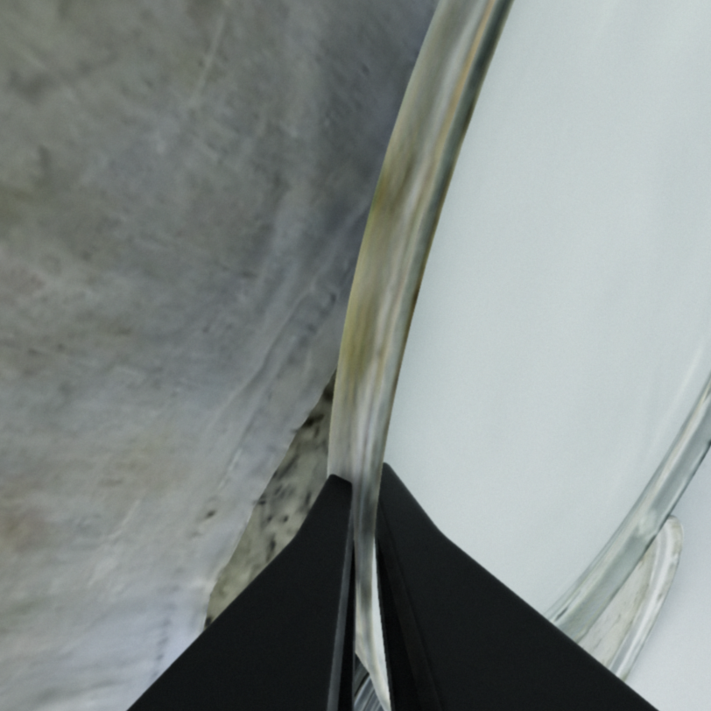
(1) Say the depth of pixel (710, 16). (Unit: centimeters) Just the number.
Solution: 15.9
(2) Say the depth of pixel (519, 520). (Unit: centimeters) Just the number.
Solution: 19.6
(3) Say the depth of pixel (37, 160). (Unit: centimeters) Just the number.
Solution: 14.2
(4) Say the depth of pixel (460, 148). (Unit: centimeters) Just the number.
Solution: 7.5
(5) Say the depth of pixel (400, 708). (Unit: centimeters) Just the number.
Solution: 8.8
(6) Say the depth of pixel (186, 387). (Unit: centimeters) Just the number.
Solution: 19.6
